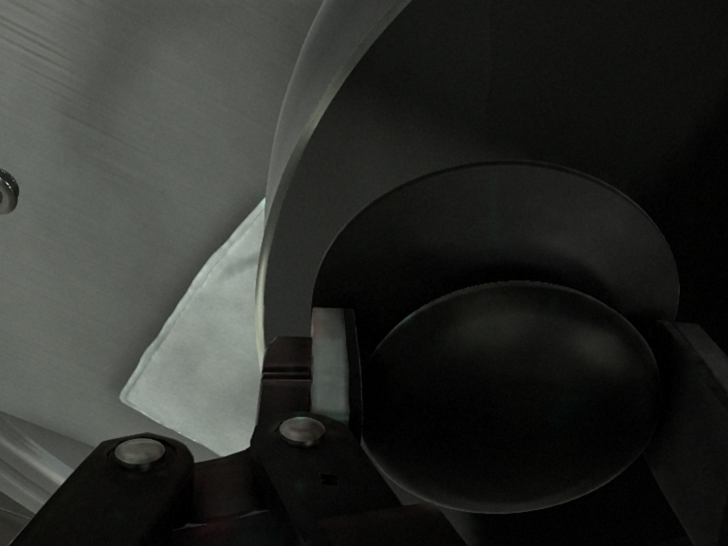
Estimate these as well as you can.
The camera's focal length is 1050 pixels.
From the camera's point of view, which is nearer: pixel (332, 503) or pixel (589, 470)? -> pixel (332, 503)
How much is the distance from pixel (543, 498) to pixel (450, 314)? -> roughly 37 mm
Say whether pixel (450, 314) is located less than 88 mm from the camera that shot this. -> no
